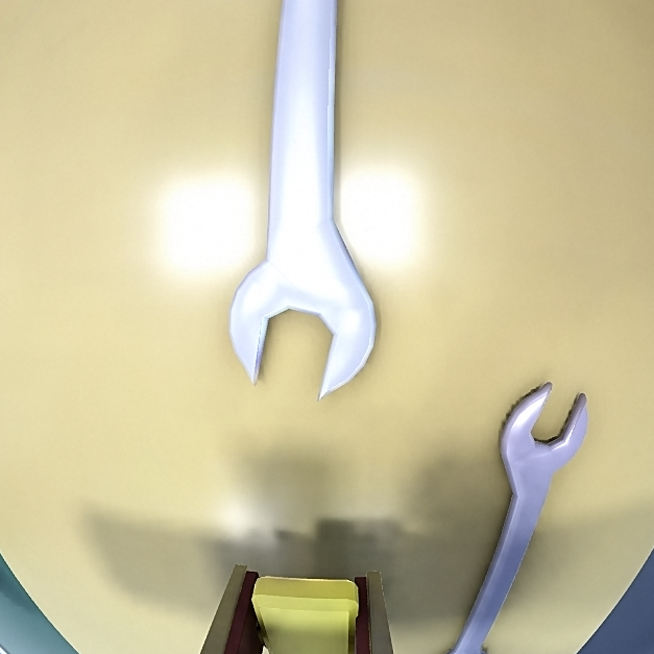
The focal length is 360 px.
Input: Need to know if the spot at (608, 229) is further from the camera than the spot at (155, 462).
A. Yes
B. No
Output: B
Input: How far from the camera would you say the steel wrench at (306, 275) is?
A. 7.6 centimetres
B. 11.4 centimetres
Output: A
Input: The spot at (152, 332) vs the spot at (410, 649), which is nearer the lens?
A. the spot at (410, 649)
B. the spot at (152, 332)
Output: B
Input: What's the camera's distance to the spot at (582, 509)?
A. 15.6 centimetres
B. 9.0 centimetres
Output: B
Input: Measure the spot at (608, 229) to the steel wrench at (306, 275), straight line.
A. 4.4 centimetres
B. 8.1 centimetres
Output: B
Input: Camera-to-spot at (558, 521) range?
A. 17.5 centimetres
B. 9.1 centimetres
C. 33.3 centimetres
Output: B
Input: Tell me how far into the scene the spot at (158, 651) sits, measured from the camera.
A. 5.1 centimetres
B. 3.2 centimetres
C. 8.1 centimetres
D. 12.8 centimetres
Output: D
